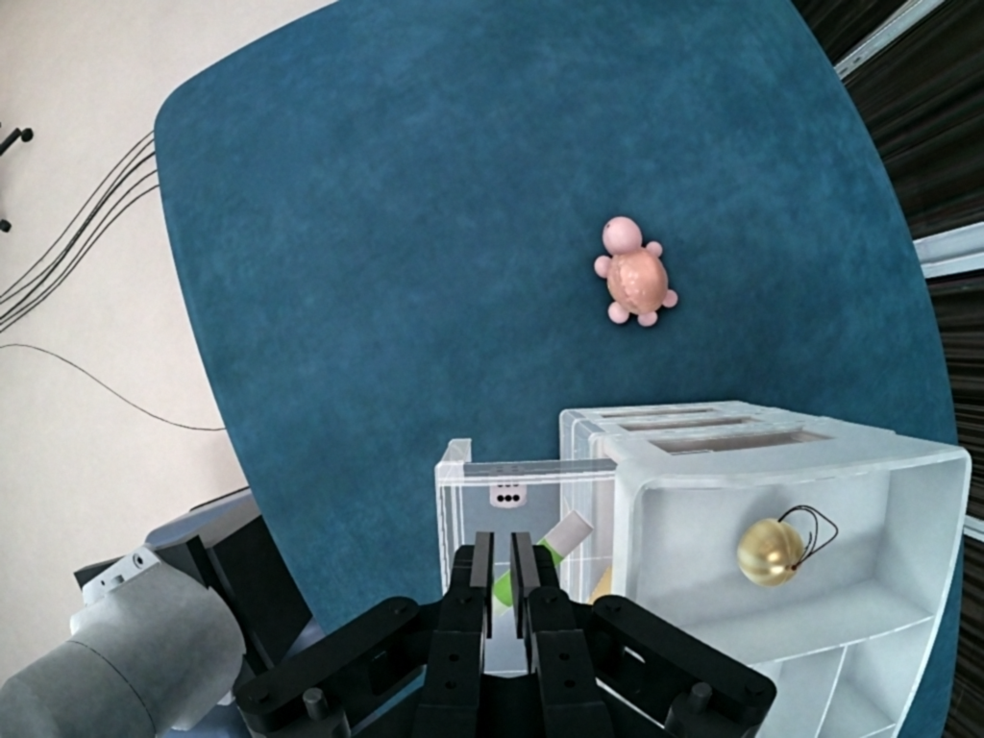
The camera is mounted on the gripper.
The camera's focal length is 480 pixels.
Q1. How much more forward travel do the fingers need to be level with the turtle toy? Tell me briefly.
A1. Roughly 198 mm ahead of the tips.

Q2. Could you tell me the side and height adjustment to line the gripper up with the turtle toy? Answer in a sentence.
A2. Jog 112 mm right and 99 mm up.

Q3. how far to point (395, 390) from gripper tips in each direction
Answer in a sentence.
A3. Move the gripper 80 mm left, 13 mm up and 217 mm forward.

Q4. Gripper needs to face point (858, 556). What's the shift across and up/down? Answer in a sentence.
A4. Translate 182 mm right and 27 mm down.

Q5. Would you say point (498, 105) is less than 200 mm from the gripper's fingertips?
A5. no

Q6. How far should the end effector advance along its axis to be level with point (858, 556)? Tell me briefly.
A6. About 12 mm, forward only.

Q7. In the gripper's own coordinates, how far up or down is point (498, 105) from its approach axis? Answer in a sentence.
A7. The up/down move of the end effector in its own frame that lines it up with point (498, 105) is 252 mm up.

